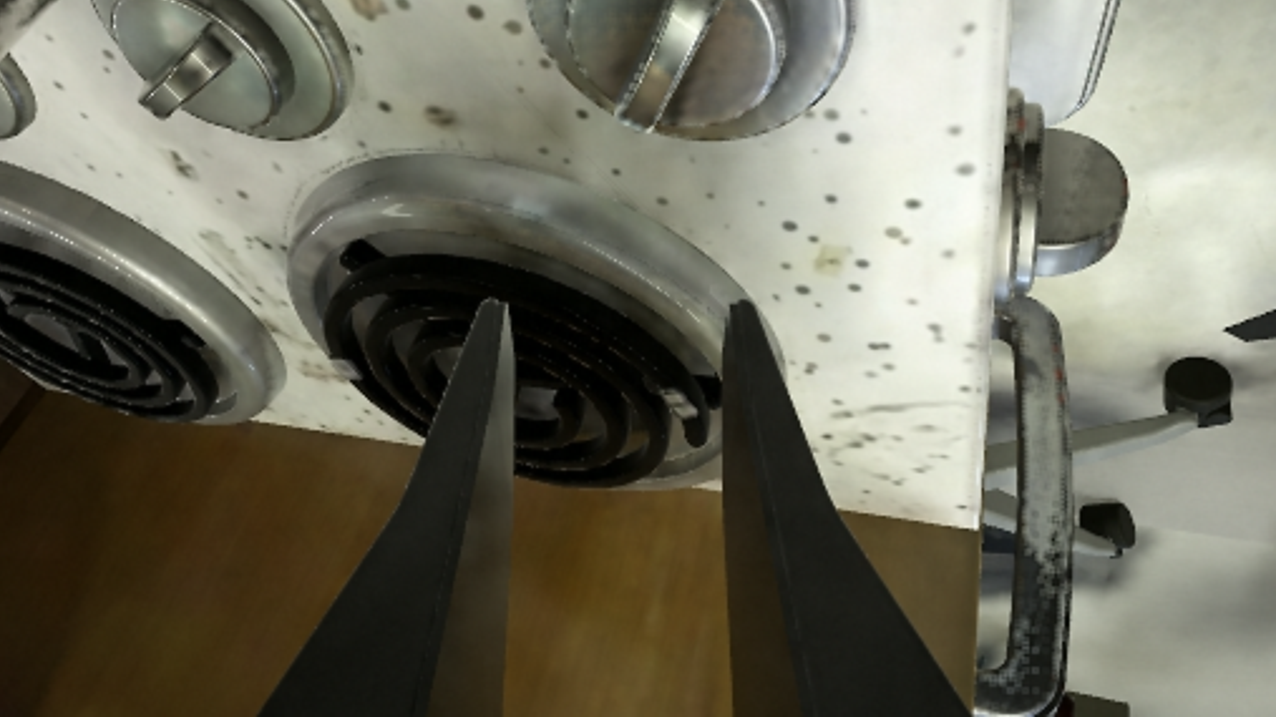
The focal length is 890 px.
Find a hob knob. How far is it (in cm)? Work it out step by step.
Location: (693, 36)
Edges: (566, 26), (789, 26)
Span in the image = 789 - 566 = 223 px
Physical span ~ 3.3 cm
Depth = focal length * physical span / span in the image = 890 * 3.3 / 223 = 13.2 cm
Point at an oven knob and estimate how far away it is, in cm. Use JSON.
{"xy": [1058, 197], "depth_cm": 21.3}
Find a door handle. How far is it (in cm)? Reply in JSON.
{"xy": [1030, 637], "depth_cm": 27.1}
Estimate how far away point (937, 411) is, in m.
0.211
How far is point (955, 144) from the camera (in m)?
0.148
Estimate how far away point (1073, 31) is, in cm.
26.6
